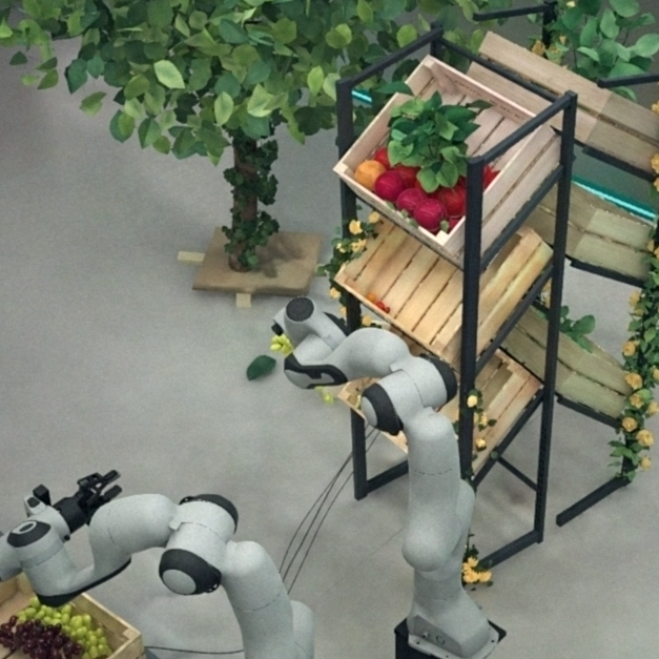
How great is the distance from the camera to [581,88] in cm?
346.5

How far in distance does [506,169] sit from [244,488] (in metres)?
1.572

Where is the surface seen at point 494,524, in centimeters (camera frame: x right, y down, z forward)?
(50.0, 59.2, 426.6)

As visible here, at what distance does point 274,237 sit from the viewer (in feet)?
17.981

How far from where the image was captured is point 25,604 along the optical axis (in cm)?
343.3

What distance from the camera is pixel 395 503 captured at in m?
4.350

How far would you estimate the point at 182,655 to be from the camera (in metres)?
3.905

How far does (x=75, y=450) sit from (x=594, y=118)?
6.832 feet

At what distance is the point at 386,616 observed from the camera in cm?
399.4

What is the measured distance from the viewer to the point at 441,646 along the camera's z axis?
327.3cm

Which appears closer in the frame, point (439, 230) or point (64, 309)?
point (439, 230)

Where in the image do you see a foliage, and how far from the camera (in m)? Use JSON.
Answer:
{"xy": [592, 65], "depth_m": 3.655}

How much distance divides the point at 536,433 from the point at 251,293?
1234 millimetres

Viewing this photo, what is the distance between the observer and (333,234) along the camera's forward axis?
5.543 metres

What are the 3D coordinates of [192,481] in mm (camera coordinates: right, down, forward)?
(-432, 482, 4454)

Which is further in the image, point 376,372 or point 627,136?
point 627,136

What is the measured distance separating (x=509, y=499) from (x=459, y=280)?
0.933 meters

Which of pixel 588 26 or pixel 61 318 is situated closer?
pixel 588 26
